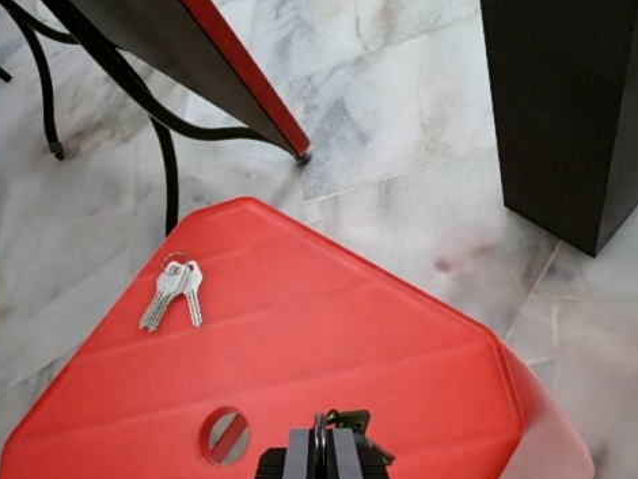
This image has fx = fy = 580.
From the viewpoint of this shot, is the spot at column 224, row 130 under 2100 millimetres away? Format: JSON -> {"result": true}
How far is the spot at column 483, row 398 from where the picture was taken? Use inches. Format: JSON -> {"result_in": 12.3}
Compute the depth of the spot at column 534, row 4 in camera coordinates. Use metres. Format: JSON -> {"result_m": 0.472}
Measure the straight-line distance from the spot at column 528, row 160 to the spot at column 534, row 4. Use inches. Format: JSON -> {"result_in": 9.6}
